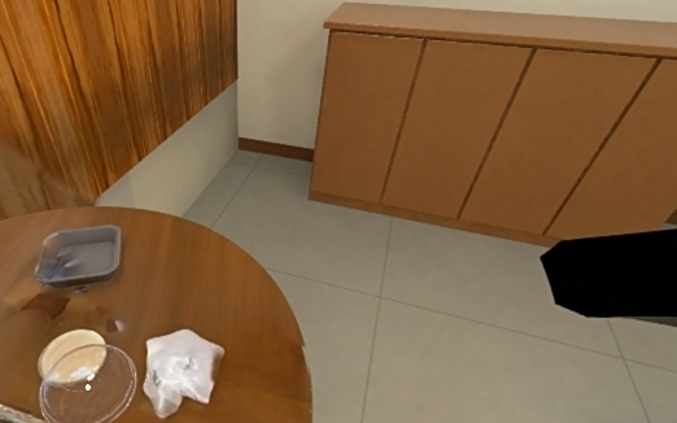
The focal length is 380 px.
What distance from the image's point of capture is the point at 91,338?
1.175 feet

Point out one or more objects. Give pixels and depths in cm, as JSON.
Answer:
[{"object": "white plastic bag", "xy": [184, 353], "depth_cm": 36.2}, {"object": "grey plastic container", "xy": [59, 257], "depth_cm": 44.8}]

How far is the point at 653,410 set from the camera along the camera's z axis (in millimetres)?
1378

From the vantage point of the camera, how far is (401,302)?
5.099 ft

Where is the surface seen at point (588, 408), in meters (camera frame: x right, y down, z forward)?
(0.707, 0.626, 1.334)

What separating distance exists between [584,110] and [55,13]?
171.5 cm

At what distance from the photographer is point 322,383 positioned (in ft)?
3.903

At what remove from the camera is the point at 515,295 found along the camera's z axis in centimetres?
170.8

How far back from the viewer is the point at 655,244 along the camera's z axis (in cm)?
1.7

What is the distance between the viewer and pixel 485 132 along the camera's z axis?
175.0 cm

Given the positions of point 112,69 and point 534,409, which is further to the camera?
point 534,409

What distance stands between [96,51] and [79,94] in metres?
0.141

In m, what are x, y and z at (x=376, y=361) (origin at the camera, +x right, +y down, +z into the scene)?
(0.091, 0.522, 1.306)

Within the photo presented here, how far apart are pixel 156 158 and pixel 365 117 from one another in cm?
89.2

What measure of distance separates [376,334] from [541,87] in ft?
3.426

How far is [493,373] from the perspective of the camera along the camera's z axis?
53.87 inches

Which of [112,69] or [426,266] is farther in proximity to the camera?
[426,266]

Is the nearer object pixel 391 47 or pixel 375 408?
pixel 375 408
